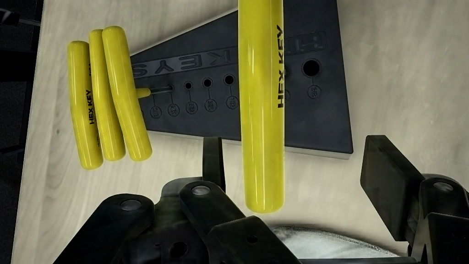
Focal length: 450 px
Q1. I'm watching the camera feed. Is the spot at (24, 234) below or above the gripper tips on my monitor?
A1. below

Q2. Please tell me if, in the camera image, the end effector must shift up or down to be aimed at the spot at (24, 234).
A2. down

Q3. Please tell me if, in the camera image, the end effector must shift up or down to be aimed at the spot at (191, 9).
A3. up

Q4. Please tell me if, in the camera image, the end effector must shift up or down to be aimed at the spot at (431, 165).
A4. down

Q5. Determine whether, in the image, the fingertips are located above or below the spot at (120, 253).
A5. above

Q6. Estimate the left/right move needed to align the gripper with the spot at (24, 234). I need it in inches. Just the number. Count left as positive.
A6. 8.0

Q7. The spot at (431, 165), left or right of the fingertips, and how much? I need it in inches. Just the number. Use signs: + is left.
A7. -5.9

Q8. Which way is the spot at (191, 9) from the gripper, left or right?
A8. left

